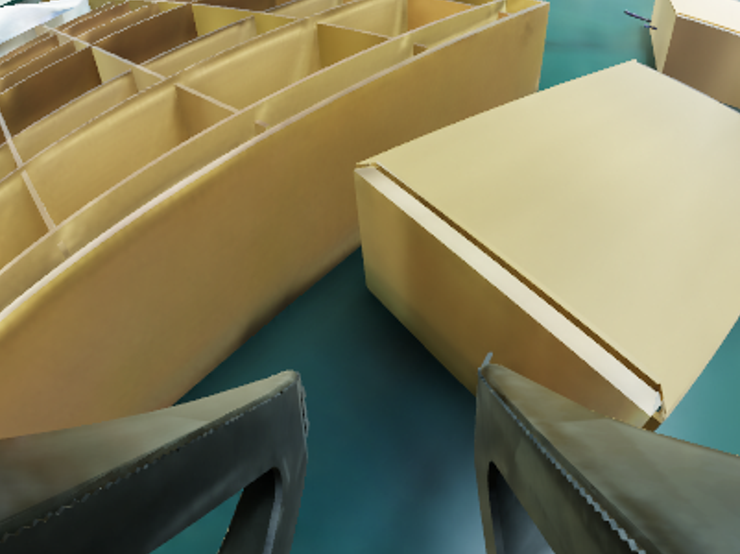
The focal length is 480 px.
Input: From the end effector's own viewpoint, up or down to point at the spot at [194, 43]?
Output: up
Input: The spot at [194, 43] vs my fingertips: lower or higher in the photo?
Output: higher
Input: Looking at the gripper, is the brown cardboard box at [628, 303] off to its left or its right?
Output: right
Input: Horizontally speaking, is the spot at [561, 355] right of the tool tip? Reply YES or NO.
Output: YES
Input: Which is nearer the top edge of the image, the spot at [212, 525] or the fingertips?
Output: the fingertips
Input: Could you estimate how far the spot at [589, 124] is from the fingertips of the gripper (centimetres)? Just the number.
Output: 12.6
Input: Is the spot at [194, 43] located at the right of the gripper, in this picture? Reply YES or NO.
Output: NO
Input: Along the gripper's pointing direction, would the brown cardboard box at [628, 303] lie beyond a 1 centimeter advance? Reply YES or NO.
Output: YES
